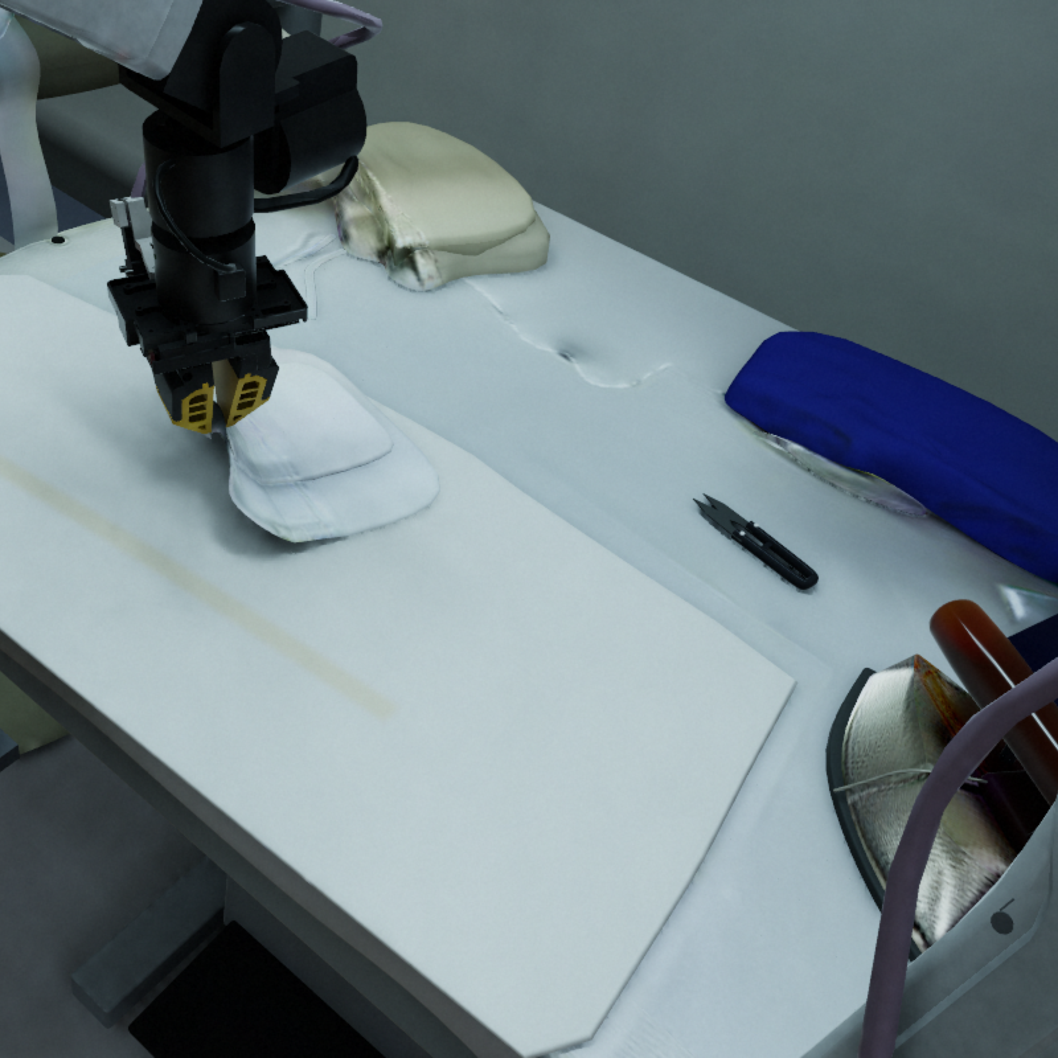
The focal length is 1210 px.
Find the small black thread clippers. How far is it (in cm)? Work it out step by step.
Position in the image: (724, 517)
Edge pixels: (714, 507), (814, 584)
Span in pixels = sqrt((814 - 714)^2 + (584 - 507)^2) = 126 px
Physical span: about 8.8 cm
Distance from the camera = focal length * physical span / span in pixels = 1210 * 8.8 / 126 = 84.5 cm
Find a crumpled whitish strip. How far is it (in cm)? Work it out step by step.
Position in the image: (899, 501)
Edge pixels: (764, 441), (925, 510)
Span in pixels = sqrt((925 - 764)^2 + (510 - 441)^2) = 175 px
Physical span: about 12.3 cm
Distance from the camera = focal length * physical span / span in pixels = 1210 * 12.3 / 175 = 85.0 cm
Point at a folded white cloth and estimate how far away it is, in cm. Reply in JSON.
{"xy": [312, 456], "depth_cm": 82.2}
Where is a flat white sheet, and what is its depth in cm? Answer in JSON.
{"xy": [418, 758], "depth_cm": 66.8}
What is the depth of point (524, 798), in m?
0.657
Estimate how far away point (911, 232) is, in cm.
140.2
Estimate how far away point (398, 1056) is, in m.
1.186
